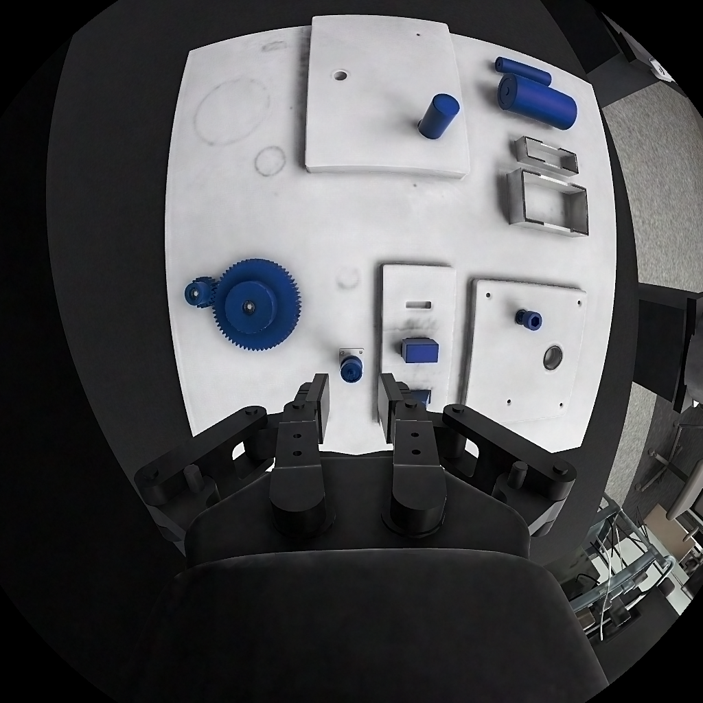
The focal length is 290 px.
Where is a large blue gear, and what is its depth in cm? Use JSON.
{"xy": [276, 309], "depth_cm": 18.1}
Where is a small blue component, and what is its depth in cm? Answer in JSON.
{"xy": [351, 363], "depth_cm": 17.7}
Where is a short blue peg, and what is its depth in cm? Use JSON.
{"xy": [438, 123], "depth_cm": 12.7}
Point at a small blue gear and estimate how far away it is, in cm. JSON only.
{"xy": [203, 287], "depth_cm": 17.1}
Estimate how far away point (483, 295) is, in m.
0.18
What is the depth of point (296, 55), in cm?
13.7
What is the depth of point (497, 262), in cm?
18.4
